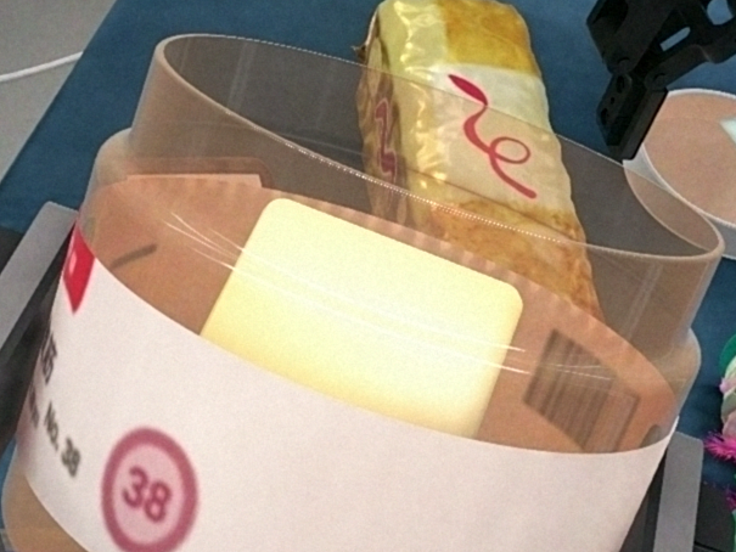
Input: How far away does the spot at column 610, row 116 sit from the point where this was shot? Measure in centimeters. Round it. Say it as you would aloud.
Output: fifty-seven centimetres
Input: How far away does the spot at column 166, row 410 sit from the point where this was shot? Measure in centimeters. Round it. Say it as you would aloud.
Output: seventeen centimetres
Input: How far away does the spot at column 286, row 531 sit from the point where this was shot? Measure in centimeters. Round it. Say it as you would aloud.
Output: seventeen centimetres
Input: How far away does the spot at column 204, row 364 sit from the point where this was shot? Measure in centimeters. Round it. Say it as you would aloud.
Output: sixteen centimetres
